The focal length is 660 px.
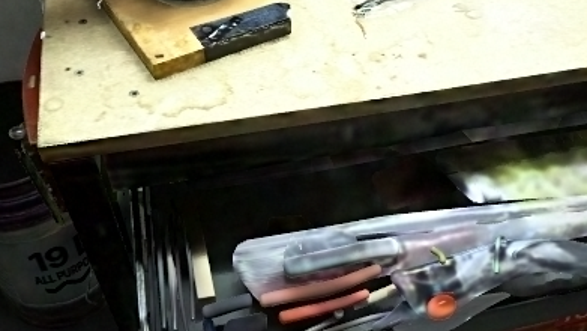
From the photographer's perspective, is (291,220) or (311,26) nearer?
(311,26)

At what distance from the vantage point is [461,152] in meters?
0.675

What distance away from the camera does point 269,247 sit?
65.3 centimetres

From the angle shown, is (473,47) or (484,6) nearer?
(473,47)

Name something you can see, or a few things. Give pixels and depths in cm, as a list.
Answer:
- wooden board (227, 20): 61.5 cm
- pale flat strip (198, 267): 66.0 cm

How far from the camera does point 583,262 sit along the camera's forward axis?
617 mm

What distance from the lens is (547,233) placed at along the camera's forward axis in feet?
2.175

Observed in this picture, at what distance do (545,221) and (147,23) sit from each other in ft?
1.441

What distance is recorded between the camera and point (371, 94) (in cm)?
58.0

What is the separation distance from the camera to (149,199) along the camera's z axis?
76.5 centimetres

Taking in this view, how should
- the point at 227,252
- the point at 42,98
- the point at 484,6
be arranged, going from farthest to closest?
the point at 227,252, the point at 484,6, the point at 42,98

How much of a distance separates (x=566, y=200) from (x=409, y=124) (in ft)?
0.660

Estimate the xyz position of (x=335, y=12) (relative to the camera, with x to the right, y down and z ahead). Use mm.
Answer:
(43, -153, 659)

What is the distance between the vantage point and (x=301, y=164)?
62.6 cm

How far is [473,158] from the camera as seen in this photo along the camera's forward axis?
2.225 ft

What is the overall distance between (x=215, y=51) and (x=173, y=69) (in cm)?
4.1

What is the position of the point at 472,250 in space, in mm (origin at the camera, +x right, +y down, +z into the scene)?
(176, 83, 640)

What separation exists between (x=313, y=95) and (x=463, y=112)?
0.156 m
